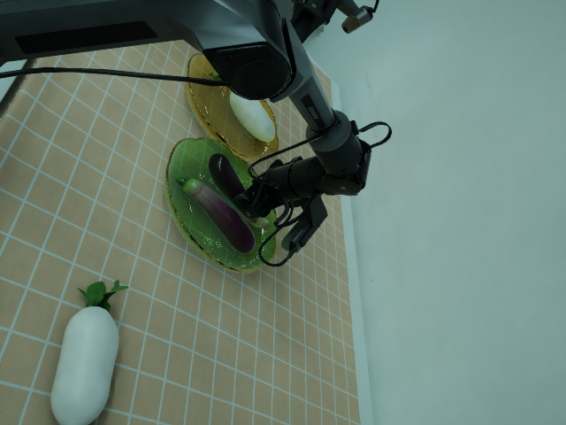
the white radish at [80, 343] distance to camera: 501 mm
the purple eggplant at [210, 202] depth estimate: 779 mm
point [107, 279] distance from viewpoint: 612 mm
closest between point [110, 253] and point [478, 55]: Point [110, 253]
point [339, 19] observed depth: 1859 mm
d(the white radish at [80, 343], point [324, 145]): 346 mm
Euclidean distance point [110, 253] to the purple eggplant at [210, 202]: 195 mm
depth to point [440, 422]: 840 mm
